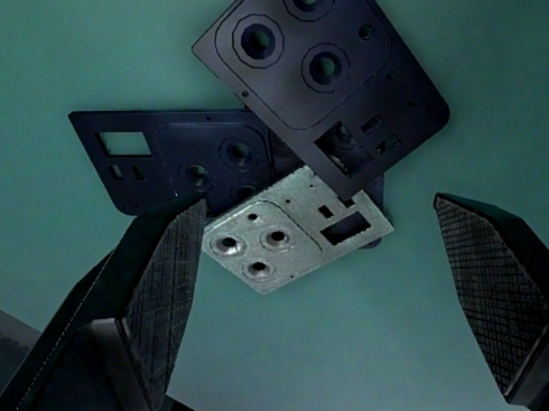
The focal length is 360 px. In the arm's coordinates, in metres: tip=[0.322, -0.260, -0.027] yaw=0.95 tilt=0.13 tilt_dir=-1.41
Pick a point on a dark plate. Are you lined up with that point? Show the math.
Dark plate: pixel (297, 40)
Where the gripper would land: (331, 132)
Offset right in the image ≈ -0.012 m
Offset up in the image ≈ 0.033 m
Image right, in the arm's axes = (cos(yaw), sin(yaw)) = (cos(0.95), sin(0.95)) = (0.582, 0.813)
Image up, in the arm's axes = (-sin(yaw), cos(yaw)) = (-0.813, 0.582)
Move = offset right · image right + offset up · image up = -0.012 · (0.582, 0.813) + 0.033 · (-0.813, 0.582) = (-0.034, 0.009) m
Target = tip + move = (0.322, -0.260) + (-0.034, 0.009) = (0.288, -0.251) m
Length of the move = √((-0.034)² + 0.009²) = 0.035 m
Lined up (within 0.02 m)? 0.035 ≥ 0.02, so no
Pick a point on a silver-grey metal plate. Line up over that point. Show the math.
Silver-grey metal plate: pixel (298, 202)
Where the gripper would land: (331, 132)
Offset right in the image ≈ -0.011 m
Offset up in the image ≈ -0.029 m
Image right, in the arm's axes = (cos(yaw), sin(yaw)) = (cos(0.95), sin(0.95)) = (0.582, 0.813)
Image up, in the arm's axes = (-sin(yaw), cos(yaw)) = (-0.813, 0.582)
Move = offset right · image right + offset up · image up = -0.011 · (0.582, 0.813) + (-0.029) · (-0.813, 0.582) = (0.017, -0.026) m
Target = tip + move = (0.322, -0.260) + (0.017, -0.026) = (0.339, -0.286) m
Length of the move = √(0.017² + (-0.026)²) = 0.031 m
Lined up before the move (within 0.02 m)? 0.031 ≥ 0.02, so no
